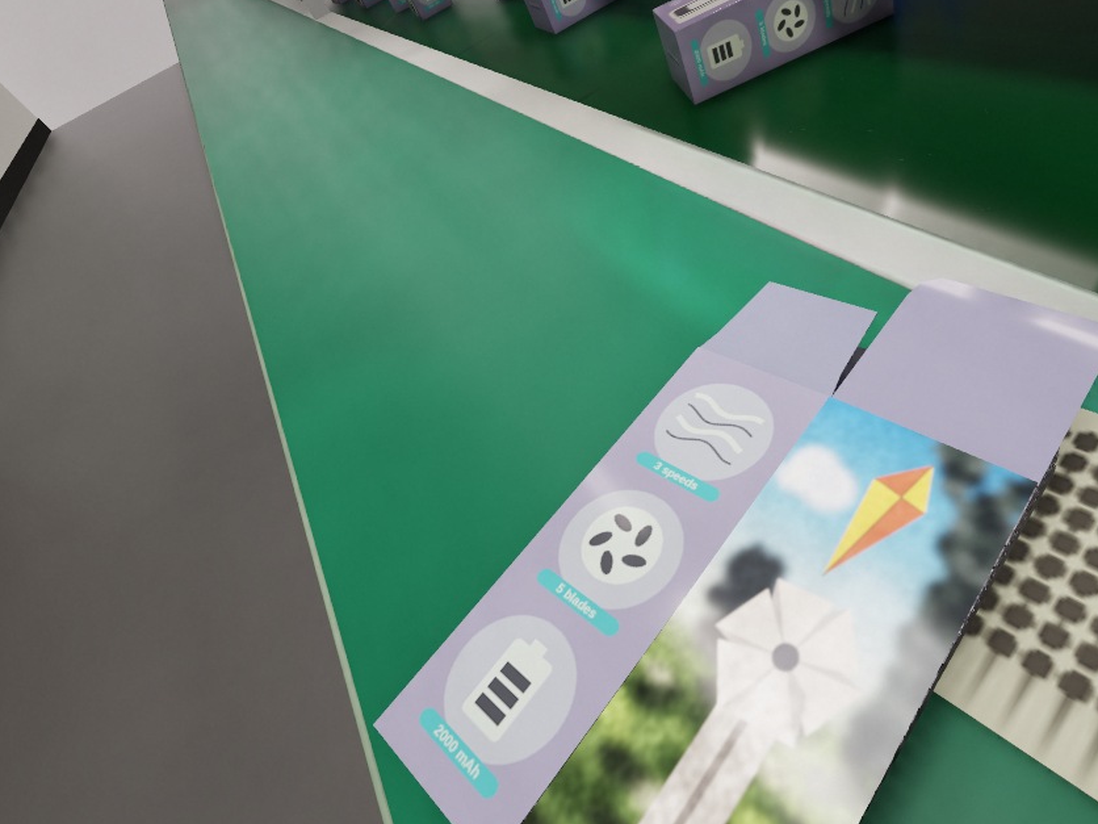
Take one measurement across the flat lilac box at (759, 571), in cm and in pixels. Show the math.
Real size ~ 13.7 cm
Edges: (613, 446), (919, 709)
Size in pixels = sqrt((919 - 613)**2 + (709 - 446)**2) = 403 px
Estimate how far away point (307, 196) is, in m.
0.771
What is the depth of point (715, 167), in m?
0.498
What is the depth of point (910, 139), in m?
0.453
